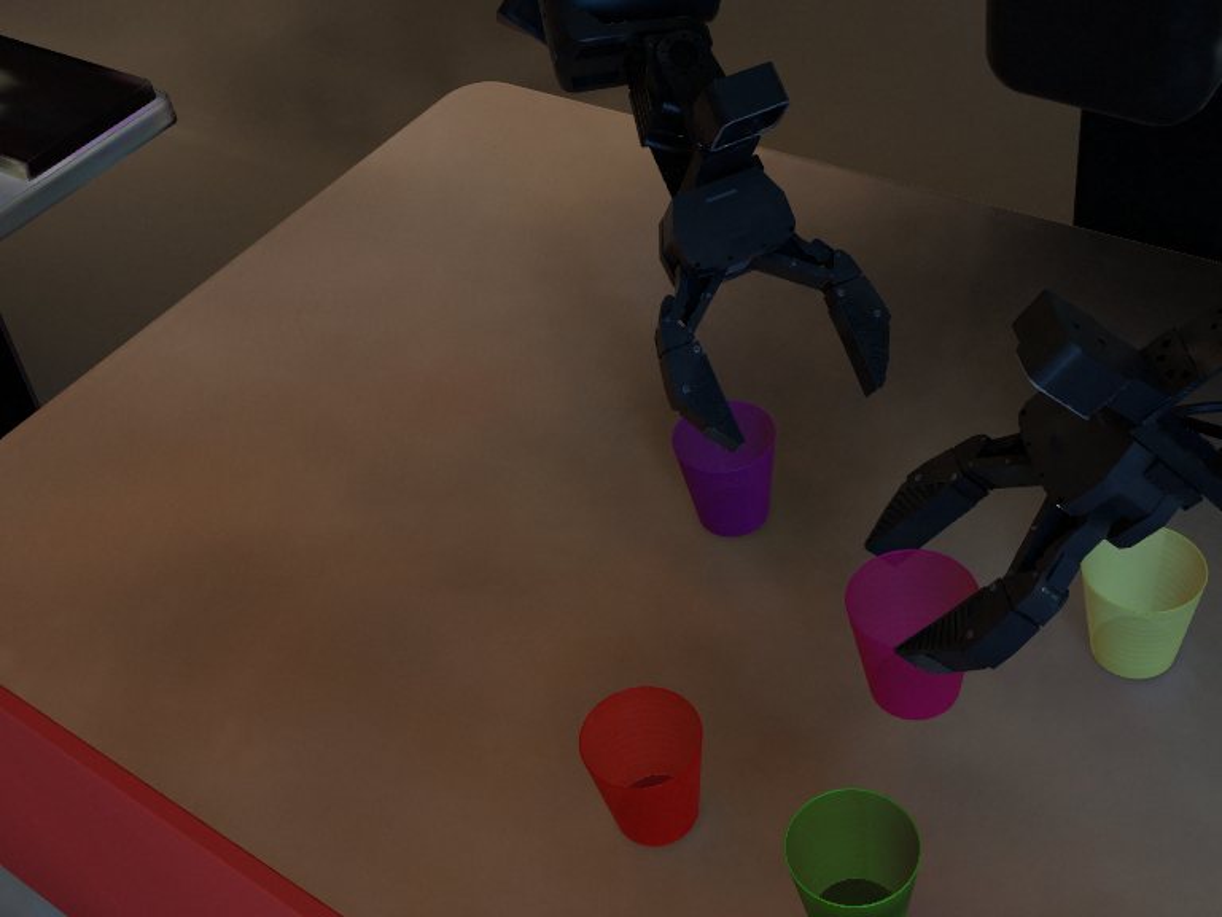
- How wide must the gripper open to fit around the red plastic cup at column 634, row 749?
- 2.9 inches
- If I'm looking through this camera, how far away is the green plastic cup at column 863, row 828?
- 35.4 inches
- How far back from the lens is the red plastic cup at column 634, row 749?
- 38.8 inches
